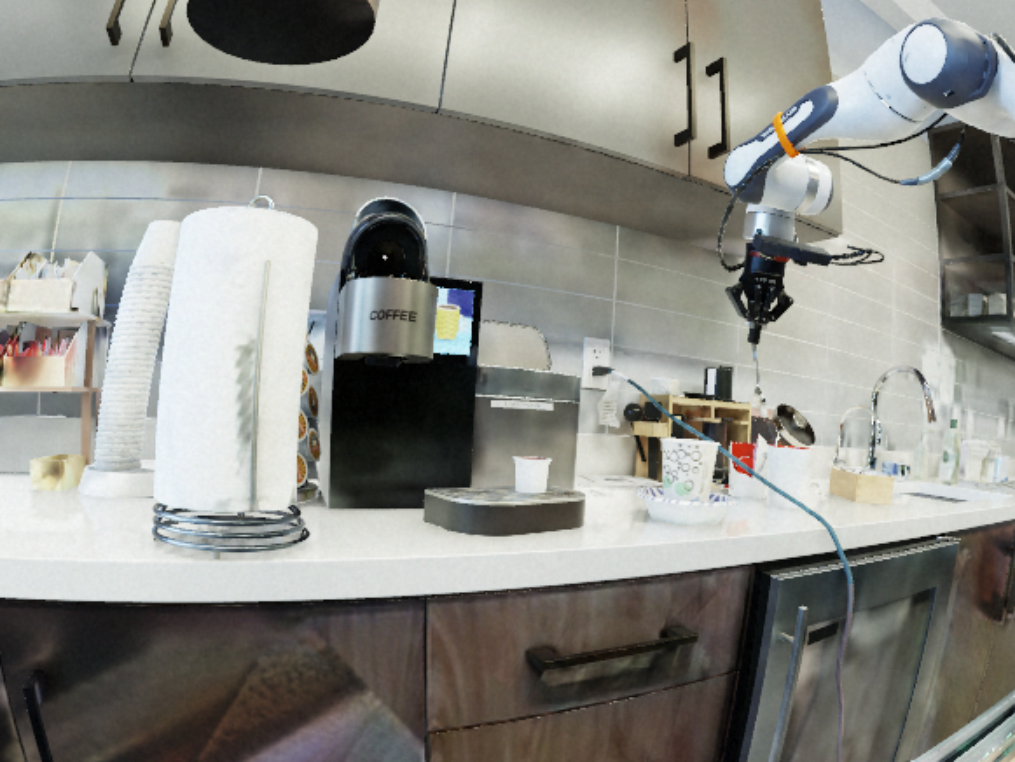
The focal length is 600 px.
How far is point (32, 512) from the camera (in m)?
0.55
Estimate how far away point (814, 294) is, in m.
1.66
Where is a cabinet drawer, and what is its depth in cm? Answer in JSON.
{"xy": [593, 654], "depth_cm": 64.3}
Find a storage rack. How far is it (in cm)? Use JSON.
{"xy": [30, 299], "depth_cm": 63.8}
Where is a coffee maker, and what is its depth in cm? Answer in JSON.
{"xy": [404, 373], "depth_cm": 80.0}
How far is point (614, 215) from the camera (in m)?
1.26
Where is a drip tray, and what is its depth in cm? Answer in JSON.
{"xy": [509, 519], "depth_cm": 68.3}
